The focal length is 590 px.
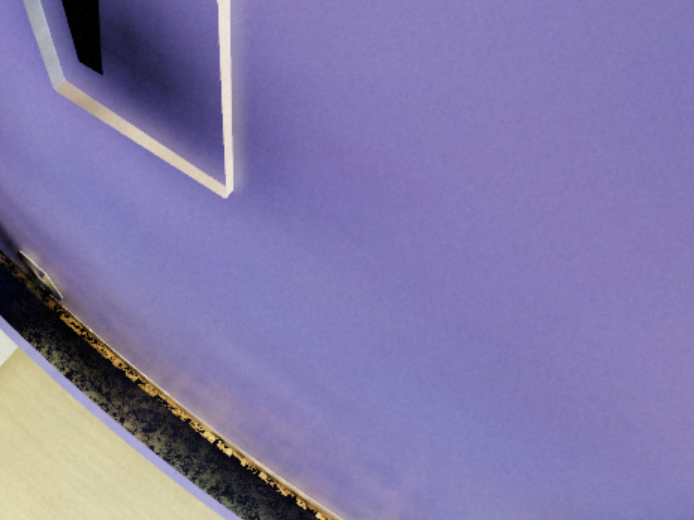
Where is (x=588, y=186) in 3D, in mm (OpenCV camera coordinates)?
(68, -20, 156)

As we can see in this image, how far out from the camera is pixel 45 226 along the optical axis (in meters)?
0.658

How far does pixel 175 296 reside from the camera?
20.08 inches

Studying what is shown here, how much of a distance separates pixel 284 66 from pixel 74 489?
126.5cm

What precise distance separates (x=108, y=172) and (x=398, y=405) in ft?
0.822

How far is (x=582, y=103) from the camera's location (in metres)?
0.137

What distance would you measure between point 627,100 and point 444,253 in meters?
0.105

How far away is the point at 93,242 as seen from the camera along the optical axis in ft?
1.819

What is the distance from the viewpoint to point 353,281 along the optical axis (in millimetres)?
284

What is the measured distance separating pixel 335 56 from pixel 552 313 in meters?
0.121

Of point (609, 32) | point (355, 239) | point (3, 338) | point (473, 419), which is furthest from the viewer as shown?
point (3, 338)

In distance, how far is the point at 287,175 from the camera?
24.3 centimetres

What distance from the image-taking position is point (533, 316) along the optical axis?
22.0cm

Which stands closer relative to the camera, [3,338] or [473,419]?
[473,419]

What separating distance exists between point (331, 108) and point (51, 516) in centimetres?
128.6

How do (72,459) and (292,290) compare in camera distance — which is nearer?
(292,290)

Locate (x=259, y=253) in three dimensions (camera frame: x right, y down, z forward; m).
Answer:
(-0.048, -0.004, 0.323)

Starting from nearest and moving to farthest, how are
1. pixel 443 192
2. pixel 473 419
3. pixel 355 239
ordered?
1. pixel 443 192
2. pixel 355 239
3. pixel 473 419

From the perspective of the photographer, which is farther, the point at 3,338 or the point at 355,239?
the point at 3,338

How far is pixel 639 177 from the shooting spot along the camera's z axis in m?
0.143

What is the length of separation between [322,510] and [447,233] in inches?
42.83

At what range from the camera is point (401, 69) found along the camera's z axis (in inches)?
6.40

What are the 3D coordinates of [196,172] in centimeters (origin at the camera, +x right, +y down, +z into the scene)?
(-7.5, -4.4, 28.6)
